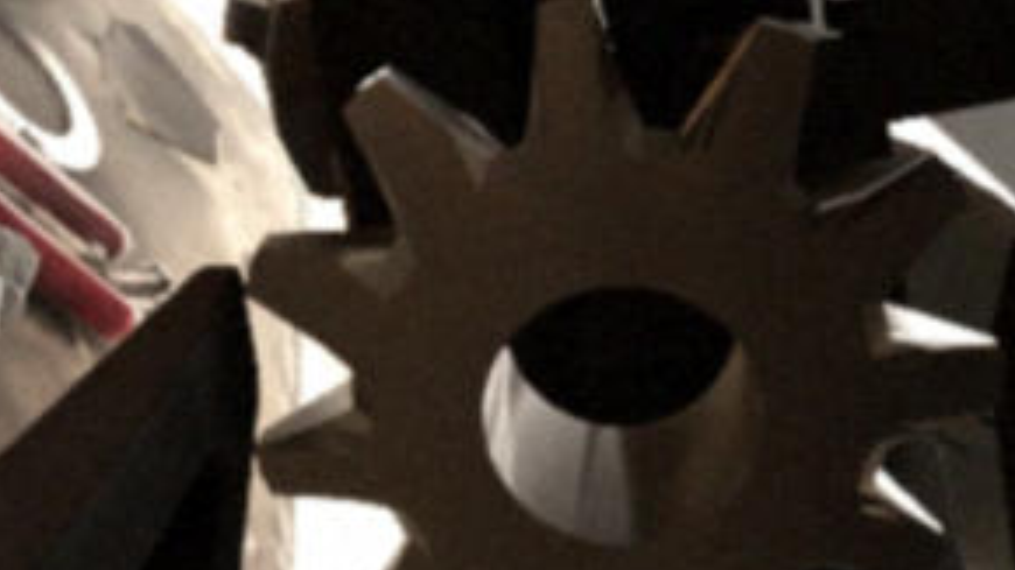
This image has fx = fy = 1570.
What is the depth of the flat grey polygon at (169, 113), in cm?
69.5
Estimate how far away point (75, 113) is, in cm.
60.9
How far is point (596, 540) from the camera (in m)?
0.12
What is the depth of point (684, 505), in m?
0.12
